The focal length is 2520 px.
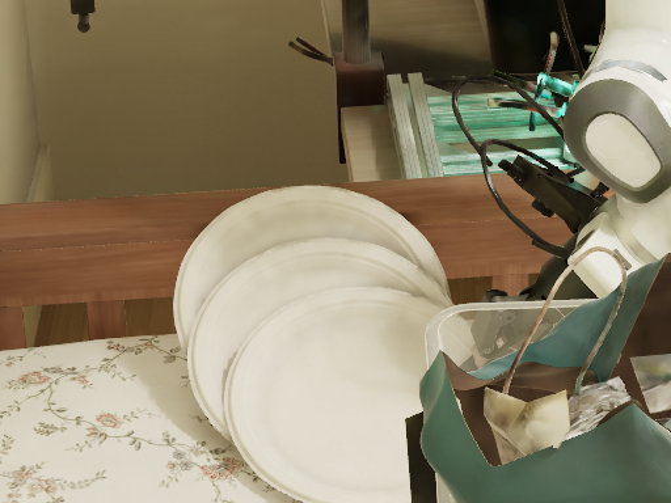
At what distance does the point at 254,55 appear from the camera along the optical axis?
3.995 metres

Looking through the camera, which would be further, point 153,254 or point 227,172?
point 227,172

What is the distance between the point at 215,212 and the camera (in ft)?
7.920

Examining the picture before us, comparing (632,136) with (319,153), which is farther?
(319,153)

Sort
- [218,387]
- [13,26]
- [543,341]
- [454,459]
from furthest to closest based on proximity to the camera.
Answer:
[13,26] → [218,387] → [543,341] → [454,459]

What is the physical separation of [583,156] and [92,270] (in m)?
0.562

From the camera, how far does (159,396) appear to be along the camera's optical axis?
7.664 feet

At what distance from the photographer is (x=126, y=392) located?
92.05 inches

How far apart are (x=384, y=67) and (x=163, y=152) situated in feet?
4.278

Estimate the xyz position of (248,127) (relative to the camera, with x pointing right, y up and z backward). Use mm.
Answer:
(-141, 200, -4063)

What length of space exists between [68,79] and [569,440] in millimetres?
2380

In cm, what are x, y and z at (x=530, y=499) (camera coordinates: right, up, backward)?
(13.5, -17.2, -174.7)

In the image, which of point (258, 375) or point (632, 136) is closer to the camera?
point (632, 136)

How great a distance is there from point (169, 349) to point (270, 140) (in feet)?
5.523

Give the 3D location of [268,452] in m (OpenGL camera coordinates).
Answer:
(-0.060, -0.178, -2.229)

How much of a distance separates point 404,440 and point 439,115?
51.9 cm

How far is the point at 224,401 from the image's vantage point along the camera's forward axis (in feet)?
7.439

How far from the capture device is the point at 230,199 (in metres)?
2.435

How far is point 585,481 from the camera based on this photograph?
68.76 inches

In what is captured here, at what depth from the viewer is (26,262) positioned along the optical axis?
7.998ft

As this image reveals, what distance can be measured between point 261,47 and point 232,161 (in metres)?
0.213

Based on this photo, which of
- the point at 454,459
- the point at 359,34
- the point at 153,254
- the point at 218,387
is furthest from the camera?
the point at 359,34

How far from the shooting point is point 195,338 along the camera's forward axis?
2310mm
